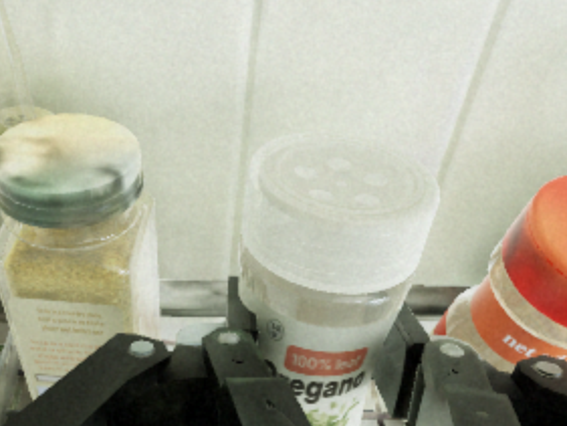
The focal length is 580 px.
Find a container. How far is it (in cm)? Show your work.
Pixel: (346, 176)
Edges: (246, 194), (429, 231)
Apparent span = √((429 − 246)² + (231 − 194)²) = 187 px
Real span ≈ 4.1 cm
Depth = focal length × real span ÷ apparent span = 580 × 4.1 ÷ 187 = 12.7 cm
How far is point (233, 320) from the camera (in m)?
0.138
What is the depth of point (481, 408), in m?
0.099
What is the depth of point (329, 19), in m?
0.197
